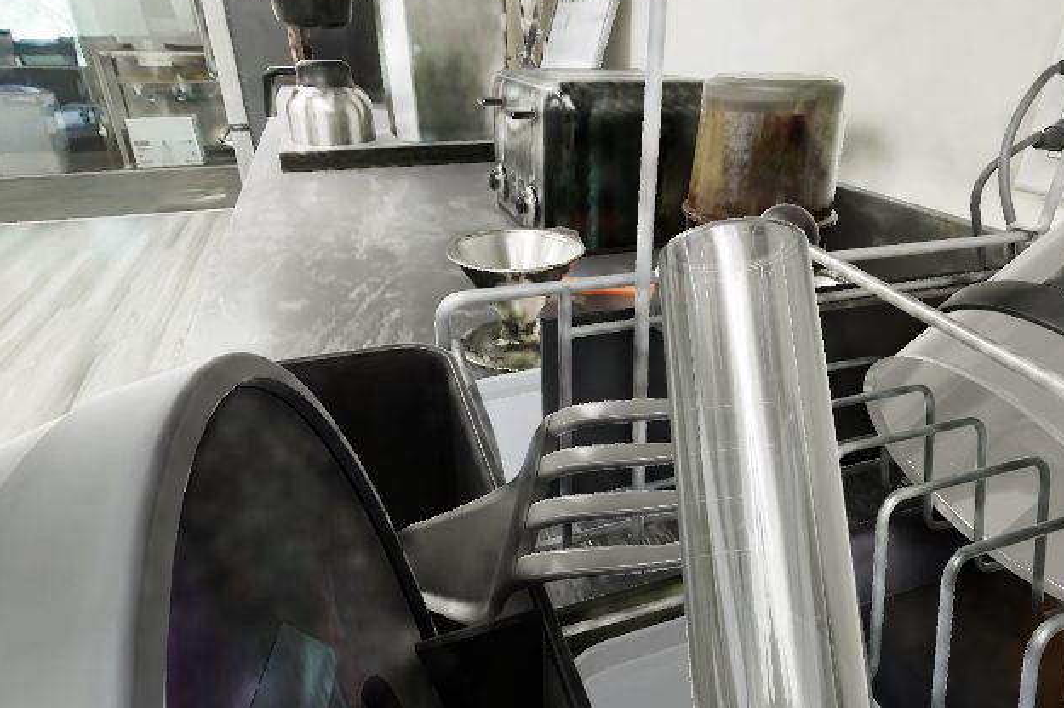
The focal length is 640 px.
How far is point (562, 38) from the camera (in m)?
1.169
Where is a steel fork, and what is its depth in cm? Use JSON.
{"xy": [484, 576], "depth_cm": 10.0}
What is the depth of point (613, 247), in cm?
75.2
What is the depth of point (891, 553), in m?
0.282
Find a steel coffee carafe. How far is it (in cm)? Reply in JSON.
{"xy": [322, 106], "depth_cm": 115.1}
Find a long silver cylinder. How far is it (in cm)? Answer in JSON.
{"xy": [792, 526], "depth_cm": 3.5}
